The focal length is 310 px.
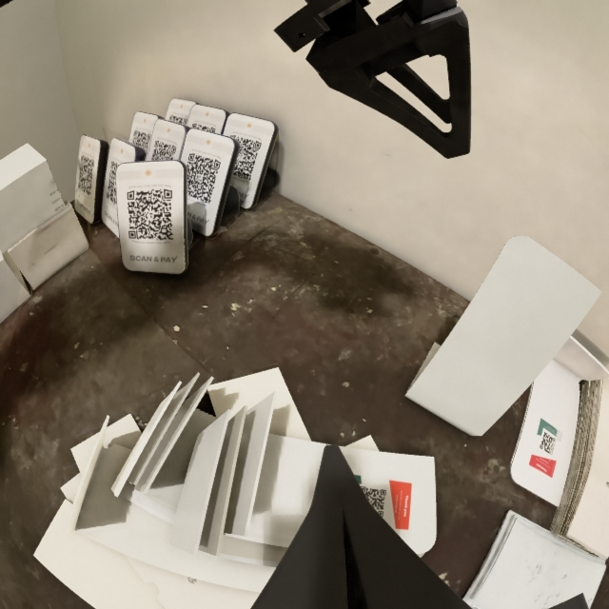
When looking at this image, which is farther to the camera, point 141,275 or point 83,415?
point 141,275

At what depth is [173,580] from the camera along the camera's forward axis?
16.5 cm

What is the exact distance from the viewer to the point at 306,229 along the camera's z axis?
474 millimetres

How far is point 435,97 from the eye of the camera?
0.476 ft

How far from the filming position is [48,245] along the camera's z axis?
34.8 centimetres

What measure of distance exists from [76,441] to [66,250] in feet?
0.982

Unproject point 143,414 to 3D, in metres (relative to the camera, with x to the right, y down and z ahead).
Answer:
(-0.169, 0.115, 0.279)

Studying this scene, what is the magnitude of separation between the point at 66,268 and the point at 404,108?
0.505 meters

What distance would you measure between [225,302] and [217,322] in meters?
0.031

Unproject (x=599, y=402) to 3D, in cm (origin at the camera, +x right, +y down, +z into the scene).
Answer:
(41.0, 13.7, 27.3)

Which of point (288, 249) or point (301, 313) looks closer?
point (301, 313)

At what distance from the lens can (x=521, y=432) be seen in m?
0.289

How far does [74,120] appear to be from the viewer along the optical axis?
955 millimetres

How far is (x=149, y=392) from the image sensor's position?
0.295 meters

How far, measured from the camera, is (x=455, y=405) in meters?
0.284

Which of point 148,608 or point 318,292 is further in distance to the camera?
point 318,292

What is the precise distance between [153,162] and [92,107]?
0.920m

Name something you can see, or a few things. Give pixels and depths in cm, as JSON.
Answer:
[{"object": "white carton", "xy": [62, 226], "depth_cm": 35.7}, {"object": "qr payment stand", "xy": [163, 184], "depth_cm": 33.2}, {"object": "white qr stand", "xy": [544, 410], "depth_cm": 30.5}]
